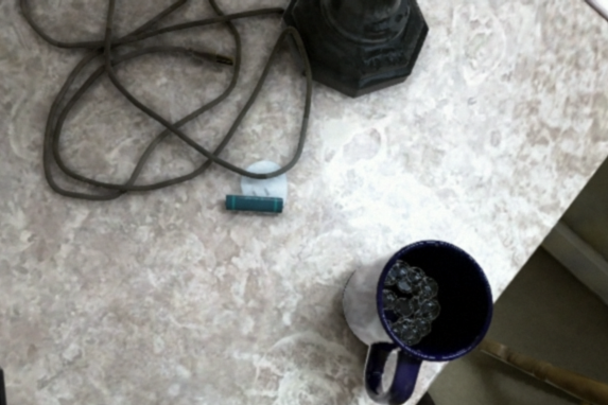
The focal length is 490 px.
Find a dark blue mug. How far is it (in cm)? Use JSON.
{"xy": [457, 291], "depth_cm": 37.9}
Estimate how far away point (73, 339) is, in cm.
39.6
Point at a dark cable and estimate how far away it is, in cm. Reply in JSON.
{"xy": [195, 50], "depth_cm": 43.6}
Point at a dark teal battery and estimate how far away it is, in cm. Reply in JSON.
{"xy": [256, 205], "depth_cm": 41.8}
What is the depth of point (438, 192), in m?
0.453
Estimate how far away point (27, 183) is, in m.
0.413
